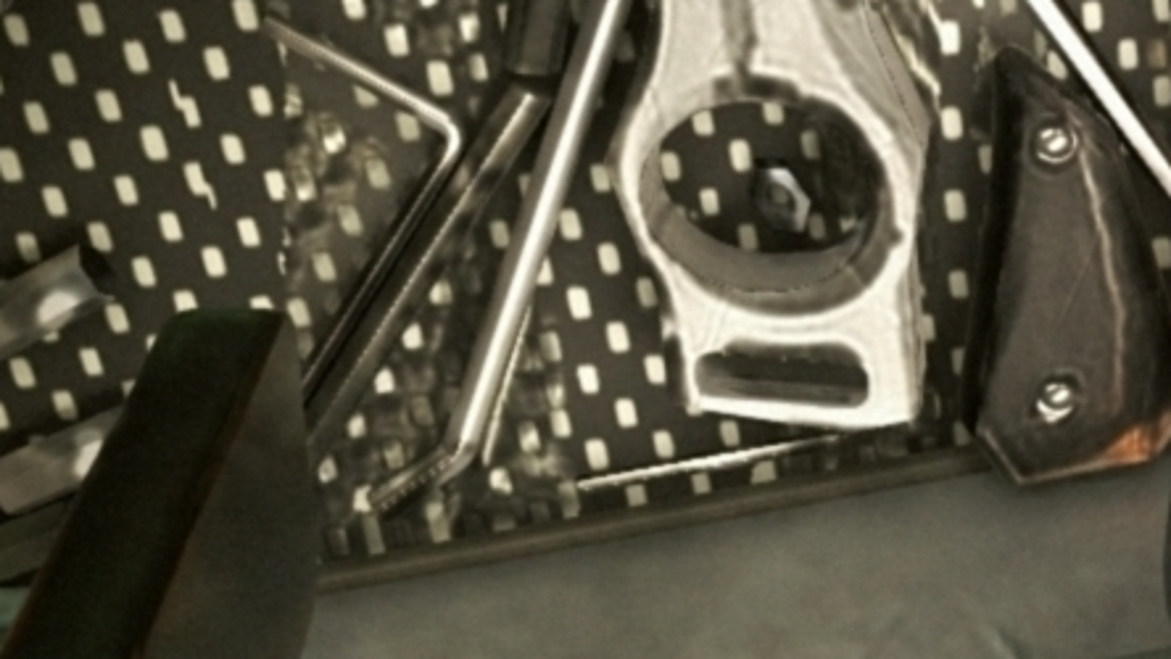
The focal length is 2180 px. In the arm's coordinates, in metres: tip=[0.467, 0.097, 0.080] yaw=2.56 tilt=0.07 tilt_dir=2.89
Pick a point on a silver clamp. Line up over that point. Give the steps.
Silver clamp: pixel (747, 32)
Going straight down, the gripper lands at: (686, 47)
Error right in the image ≈ 0.006 m
Error up in the image ≈ 0.002 m
Image right, in the arm's axes = (cos(yaw), sin(yaw)) = (cos(2.56), sin(2.56)) = (-0.836, 0.549)
Image up, in the arm's axes = (-sin(yaw), cos(yaw)) = (-0.549, -0.836)
Move = error right × image right + error up × image up = 0.006 × (-0.836, 0.549) + 0.002 × (-0.549, -0.836) = (-0.006, 0.002) m
New position = tip + move = (0.467, 0.097) + (-0.006, 0.002) = (0.461, 0.099) m
Length of the move = √((-0.006)² + 0.002²) = 0.006 m
Lined up before moving (within 0.02 m)? 0.006 < 0.02, so yes
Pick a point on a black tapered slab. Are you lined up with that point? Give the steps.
Black tapered slab: pixel (1072, 283)
Going straight down, the gripper lands at: (686, 47)
Error right in the image ≈ 0.039 m
Error up in the image ≈ -0.027 m
Image right, in the arm's axes = (cos(yaw), sin(yaw)) = (cos(2.56), sin(2.56)) = (-0.836, 0.549)
Image up, in the arm's axes = (-sin(yaw), cos(yaw)) = (-0.549, -0.836)
Move = error right × image right + error up × image up = 0.039 × (-0.836, 0.549) + (-0.027) × (-0.549, -0.836) = (-0.018, 0.044) m
New position = tip + move = (0.467, 0.097) + (-0.018, 0.044) = (0.449, 0.141) m
Length of the move = √((-0.018)² + 0.044²) = 0.048 m
Lined up (within 0.02 m)? 0.048 ≥ 0.02, so no
